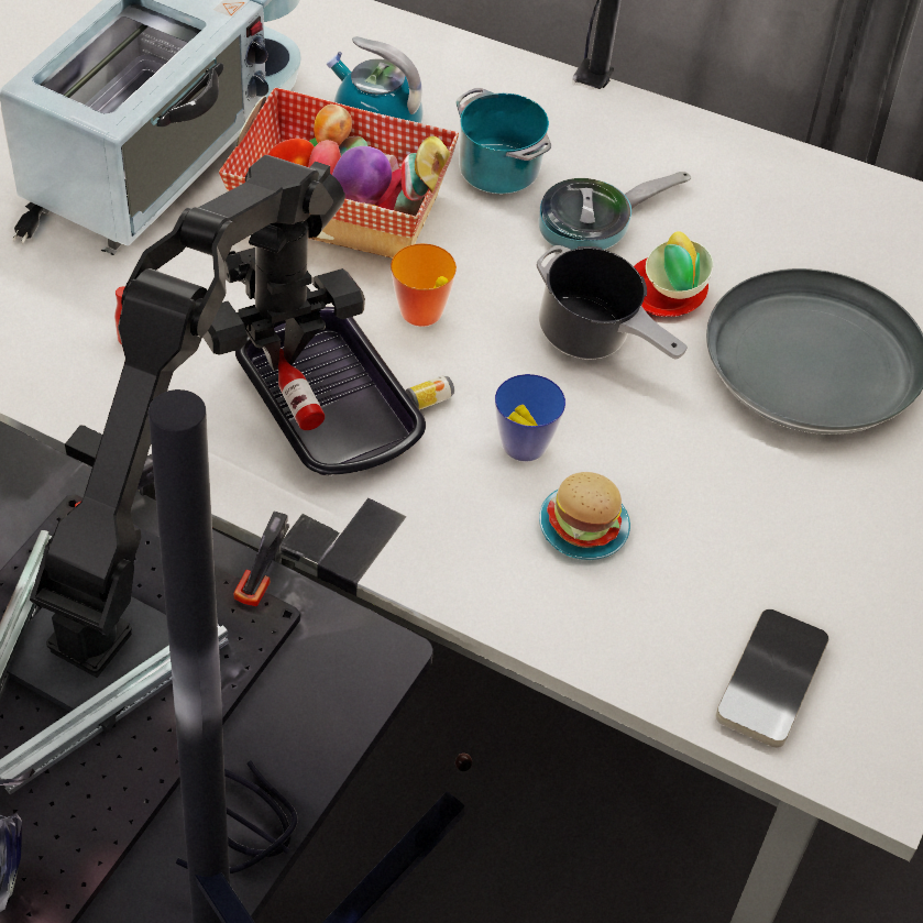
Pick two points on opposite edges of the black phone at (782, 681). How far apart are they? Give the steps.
True span ~ 7.2 cm
Opposite edges: (738, 663), (807, 692)
Span in the image = sqrt((807 - 738)**2 + (692 - 663)**2) = 75 px
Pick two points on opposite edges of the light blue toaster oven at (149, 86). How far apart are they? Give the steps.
True span ~ 24.8 cm
Opposite edges: (85, 14), (214, 159)
Span in the image = sqrt((214 - 85)**2 + (159 - 14)**2) = 194 px
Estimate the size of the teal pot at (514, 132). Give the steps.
True span ~ 13.6 cm
Opposite edges: (501, 92), (506, 193)
Span in the image = sqrt((506 - 501)**2 + (193 - 92)**2) = 101 px
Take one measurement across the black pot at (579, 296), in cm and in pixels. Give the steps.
True span ~ 12.2 cm
Opposite edges: (611, 252), (611, 354)
Span in the image = 354 - 252 = 102 px
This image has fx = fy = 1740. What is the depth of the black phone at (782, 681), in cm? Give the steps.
Depth = focal length * true span / span in the image = 1740 * 7.2 / 75 = 167.0 cm
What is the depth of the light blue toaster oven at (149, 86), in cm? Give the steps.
Depth = focal length * true span / span in the image = 1740 * 24.8 / 194 = 222.4 cm
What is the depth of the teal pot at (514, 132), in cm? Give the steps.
Depth = focal length * true span / span in the image = 1740 * 13.6 / 101 = 234.3 cm
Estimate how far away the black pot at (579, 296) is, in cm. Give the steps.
Depth = focal length * true span / span in the image = 1740 * 12.2 / 102 = 208.1 cm
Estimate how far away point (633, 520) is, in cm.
192.0
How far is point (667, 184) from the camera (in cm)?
222.9
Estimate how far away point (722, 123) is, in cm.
233.7
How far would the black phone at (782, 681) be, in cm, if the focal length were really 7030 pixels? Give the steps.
Depth = focal length * true span / span in the image = 7030 * 7.2 / 75 = 674.9 cm
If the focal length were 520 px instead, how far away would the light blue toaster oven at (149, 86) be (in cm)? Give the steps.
Depth = focal length * true span / span in the image = 520 * 24.8 / 194 = 66.5 cm
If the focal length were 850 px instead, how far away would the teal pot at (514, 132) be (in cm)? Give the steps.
Depth = focal length * true span / span in the image = 850 * 13.6 / 101 = 114.5 cm
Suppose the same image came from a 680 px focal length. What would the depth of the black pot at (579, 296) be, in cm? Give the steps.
Depth = focal length * true span / span in the image = 680 * 12.2 / 102 = 81.3 cm
